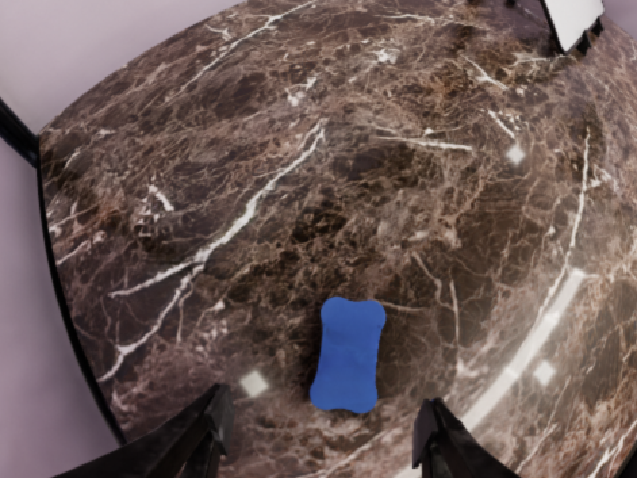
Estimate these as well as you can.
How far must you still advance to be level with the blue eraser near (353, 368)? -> 66 mm
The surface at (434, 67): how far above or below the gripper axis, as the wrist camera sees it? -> up: 138 mm
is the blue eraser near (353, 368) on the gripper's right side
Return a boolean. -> true
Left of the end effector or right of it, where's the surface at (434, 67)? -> right
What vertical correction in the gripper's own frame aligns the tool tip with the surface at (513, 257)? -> down: 14 mm
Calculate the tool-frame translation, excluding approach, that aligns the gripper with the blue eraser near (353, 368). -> right: 12 mm, down: 52 mm
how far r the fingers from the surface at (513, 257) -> 189 mm
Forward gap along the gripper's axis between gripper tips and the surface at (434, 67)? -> 280 mm
